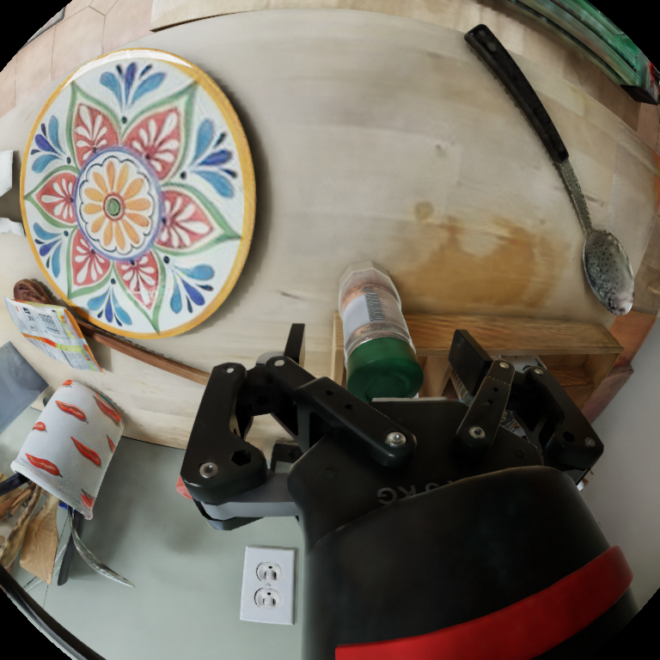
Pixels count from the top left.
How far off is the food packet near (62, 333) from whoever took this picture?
22.3 cm
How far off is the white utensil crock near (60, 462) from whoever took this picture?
22.6 cm
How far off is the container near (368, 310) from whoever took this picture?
16.8 cm
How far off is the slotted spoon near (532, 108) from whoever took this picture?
12.9 cm
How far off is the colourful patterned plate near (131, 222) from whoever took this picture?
19.0 cm
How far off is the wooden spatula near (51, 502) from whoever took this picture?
21.6 cm
